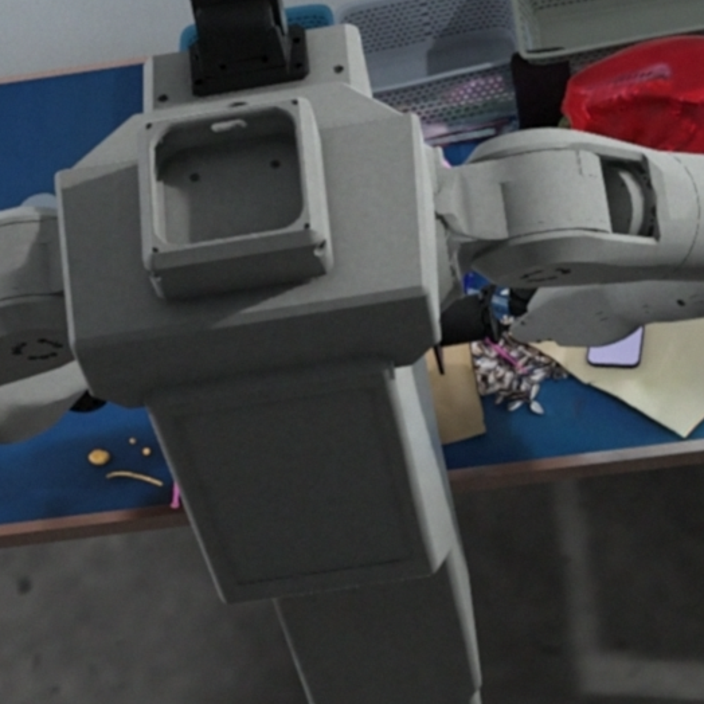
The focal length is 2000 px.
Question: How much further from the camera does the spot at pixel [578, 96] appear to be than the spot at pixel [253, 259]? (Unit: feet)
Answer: 3.9 ft

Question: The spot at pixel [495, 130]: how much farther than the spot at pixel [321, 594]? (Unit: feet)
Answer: 2.6 ft

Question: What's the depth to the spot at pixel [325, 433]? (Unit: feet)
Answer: 4.9 ft

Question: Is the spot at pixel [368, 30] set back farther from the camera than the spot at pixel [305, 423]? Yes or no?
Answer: yes

